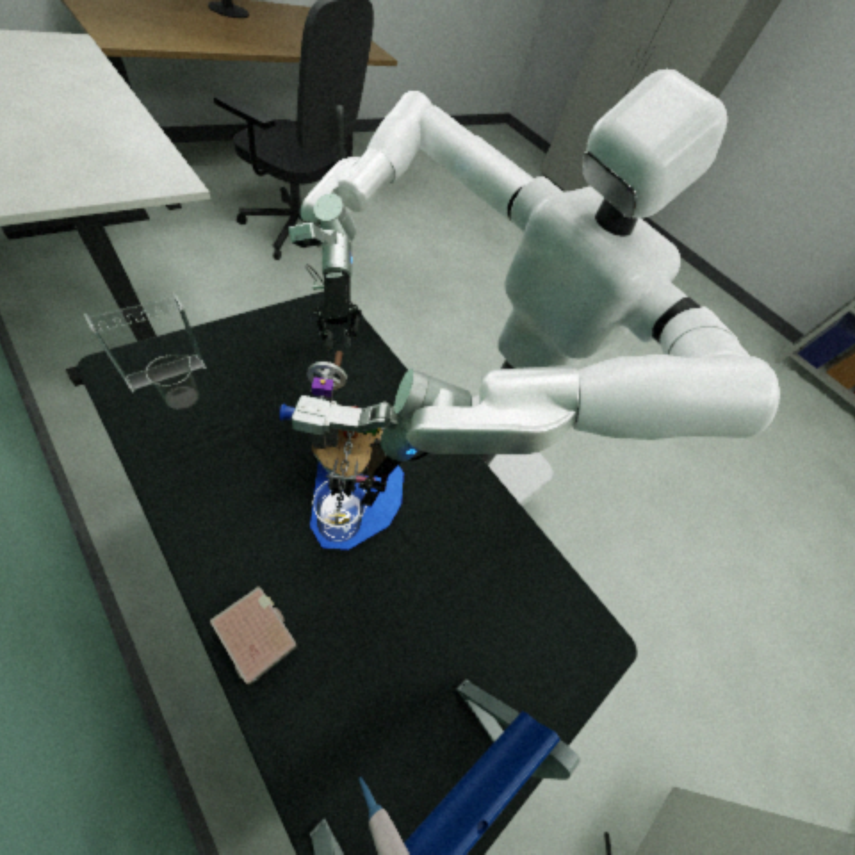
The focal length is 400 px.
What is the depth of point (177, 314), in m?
1.923
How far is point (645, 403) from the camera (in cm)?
41.4
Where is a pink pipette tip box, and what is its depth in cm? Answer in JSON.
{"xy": [241, 624], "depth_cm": 64.4}
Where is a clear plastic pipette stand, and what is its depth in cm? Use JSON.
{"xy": [109, 317], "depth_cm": 74.6}
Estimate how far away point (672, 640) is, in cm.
163.3
